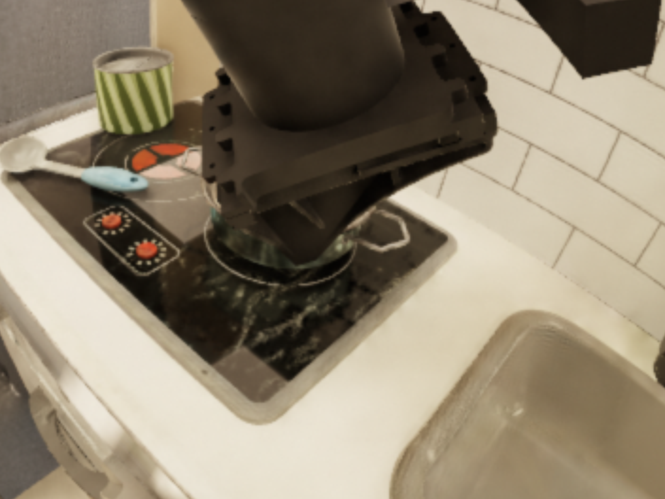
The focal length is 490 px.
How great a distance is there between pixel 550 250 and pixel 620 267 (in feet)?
0.170

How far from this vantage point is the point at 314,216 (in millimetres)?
205

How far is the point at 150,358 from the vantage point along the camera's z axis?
0.213 m

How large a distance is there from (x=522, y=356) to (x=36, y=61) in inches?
21.87

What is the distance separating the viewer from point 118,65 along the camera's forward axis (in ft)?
1.182

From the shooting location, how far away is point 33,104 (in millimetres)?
478

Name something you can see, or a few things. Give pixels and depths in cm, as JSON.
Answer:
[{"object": "spoon", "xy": [106, 178], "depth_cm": 29.3}, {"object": "green striped can", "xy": [148, 72], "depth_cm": 33.7}]

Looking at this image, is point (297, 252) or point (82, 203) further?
point (82, 203)

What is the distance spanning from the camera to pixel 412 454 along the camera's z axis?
0.193 metres

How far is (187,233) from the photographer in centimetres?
28.0

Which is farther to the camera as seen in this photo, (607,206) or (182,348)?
(607,206)

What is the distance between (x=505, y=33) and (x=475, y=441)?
0.256m

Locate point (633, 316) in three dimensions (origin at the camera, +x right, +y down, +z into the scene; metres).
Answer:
(0.211, 0.041, 0.297)

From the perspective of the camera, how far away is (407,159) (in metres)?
0.160

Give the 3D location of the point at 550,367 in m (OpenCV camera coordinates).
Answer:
(0.139, 0.071, 0.285)

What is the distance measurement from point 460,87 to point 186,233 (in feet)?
0.622

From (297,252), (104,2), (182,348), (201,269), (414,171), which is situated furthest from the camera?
(104,2)

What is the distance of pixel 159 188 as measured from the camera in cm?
31.1
